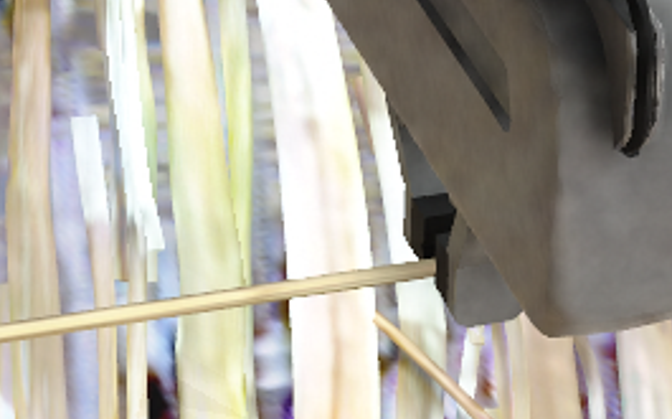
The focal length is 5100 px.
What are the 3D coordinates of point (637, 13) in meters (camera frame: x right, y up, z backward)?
(0.062, 0.040, -1.050)

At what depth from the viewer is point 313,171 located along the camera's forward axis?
1445 millimetres

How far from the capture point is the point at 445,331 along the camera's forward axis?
1.394 meters

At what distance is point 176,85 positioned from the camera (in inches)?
58.18

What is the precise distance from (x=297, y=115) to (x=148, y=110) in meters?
0.044

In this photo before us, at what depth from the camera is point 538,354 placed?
1378 millimetres

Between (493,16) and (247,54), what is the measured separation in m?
0.413

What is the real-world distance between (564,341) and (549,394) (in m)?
0.024

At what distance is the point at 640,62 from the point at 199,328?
0.342m

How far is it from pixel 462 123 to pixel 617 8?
0.243ft

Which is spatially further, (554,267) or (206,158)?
(206,158)

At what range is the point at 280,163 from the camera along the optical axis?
1.447 meters

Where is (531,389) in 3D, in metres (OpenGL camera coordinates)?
(0.052, -0.048, -1.365)

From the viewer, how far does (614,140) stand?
1.067 meters

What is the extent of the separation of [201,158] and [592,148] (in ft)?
1.267

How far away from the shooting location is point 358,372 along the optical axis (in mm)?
1371

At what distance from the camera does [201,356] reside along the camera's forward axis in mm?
1365

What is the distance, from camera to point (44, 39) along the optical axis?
149.5cm

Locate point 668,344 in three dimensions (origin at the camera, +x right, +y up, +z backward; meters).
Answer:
(0.090, -0.037, -1.387)
